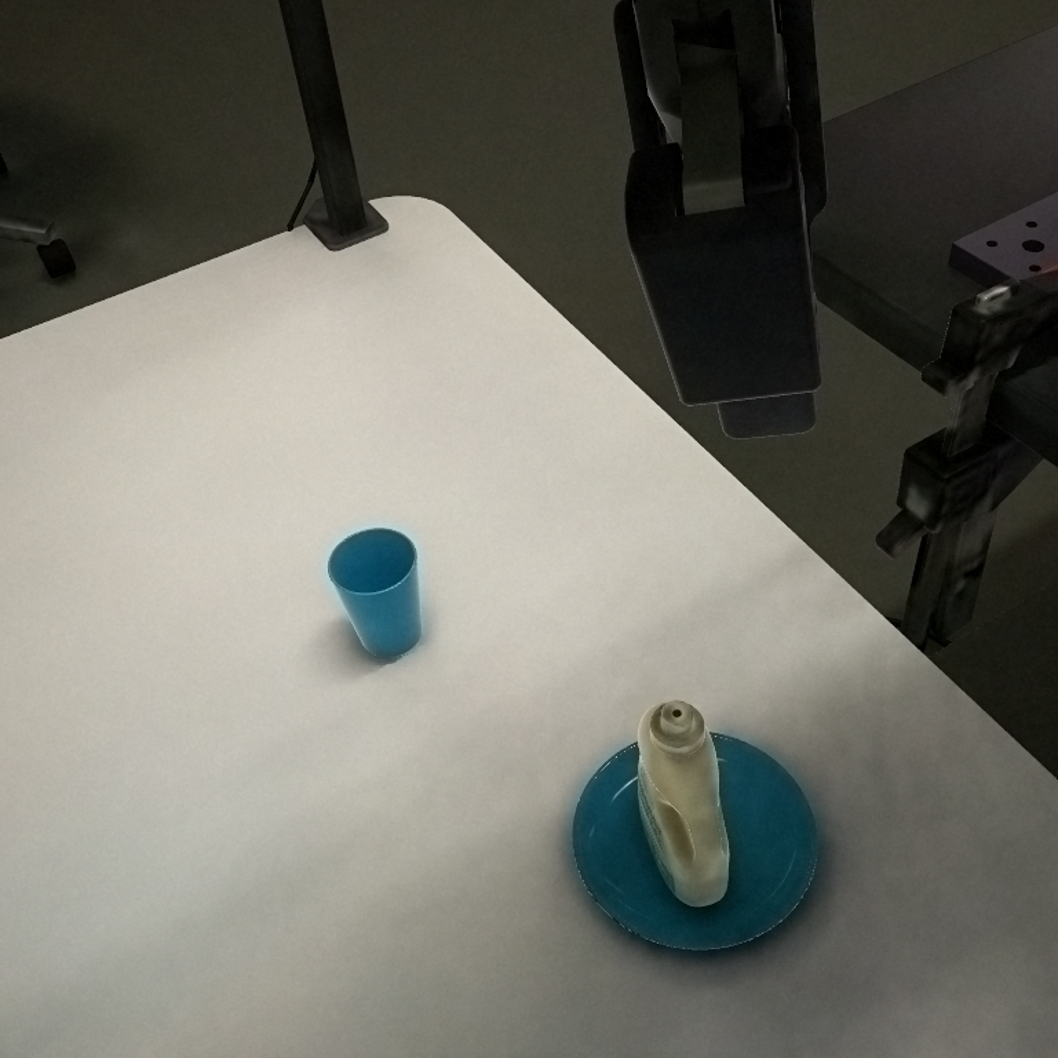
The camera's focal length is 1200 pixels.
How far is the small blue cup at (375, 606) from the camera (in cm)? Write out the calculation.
Actual size ≈ 6.2 cm
Endpoints: (369, 529), (380, 657)
Apparent size = √((380 - 369)² + (657 - 529)²) = 128 px
Distance = focal length × actual size / apparent size = 1200 × 6.2 / 128 = 58.1 cm
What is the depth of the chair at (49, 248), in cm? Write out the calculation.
Actual size ≈ 13.6 cm
Endpoints: (8, 214), (75, 269)
Apparent size = √((75 - 8)² + (269 - 214)²) = 87 px
Distance = focal length × actual size / apparent size = 1200 × 13.6 / 87 = 187.6 cm
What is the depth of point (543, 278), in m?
1.903
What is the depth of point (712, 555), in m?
0.605
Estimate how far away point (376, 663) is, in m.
0.577
